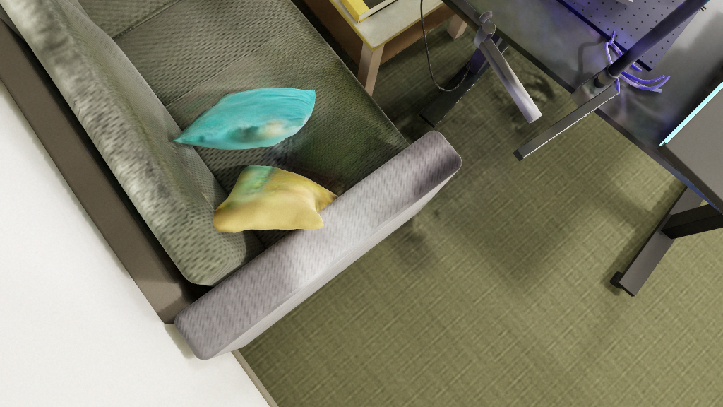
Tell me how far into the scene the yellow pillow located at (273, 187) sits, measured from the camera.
1.22 meters
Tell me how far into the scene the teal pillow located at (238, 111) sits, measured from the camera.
1.21 meters
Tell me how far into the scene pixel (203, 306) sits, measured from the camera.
1.11 meters
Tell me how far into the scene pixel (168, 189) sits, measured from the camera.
1.05 meters
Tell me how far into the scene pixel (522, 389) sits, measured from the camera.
1.76 meters
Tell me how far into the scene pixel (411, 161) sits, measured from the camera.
1.24 meters
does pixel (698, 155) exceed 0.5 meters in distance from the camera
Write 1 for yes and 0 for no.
1
